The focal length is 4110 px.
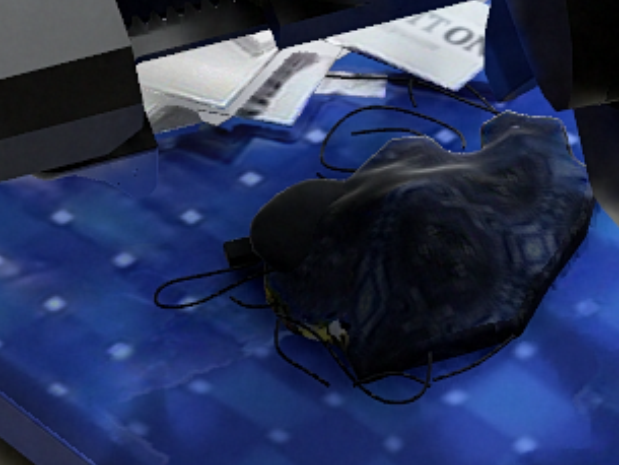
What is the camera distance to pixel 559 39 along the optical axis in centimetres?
51.4

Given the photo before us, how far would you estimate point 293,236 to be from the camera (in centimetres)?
99.8

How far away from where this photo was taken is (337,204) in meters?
1.000

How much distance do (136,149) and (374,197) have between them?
11.7cm

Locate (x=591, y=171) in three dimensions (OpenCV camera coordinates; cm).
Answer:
(3.7, -0.8, 54.6)

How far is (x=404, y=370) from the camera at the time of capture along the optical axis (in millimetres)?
979

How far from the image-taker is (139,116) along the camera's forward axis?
0.873 meters

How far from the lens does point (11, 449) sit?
100.8 centimetres

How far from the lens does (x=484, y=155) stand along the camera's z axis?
101.9 cm

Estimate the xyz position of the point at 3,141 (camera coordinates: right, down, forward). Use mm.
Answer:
(-64, -19, 863)

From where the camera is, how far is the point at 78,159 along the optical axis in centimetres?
88.1

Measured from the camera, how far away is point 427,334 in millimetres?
978

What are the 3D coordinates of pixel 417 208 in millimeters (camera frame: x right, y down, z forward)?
(26, -6, 986)
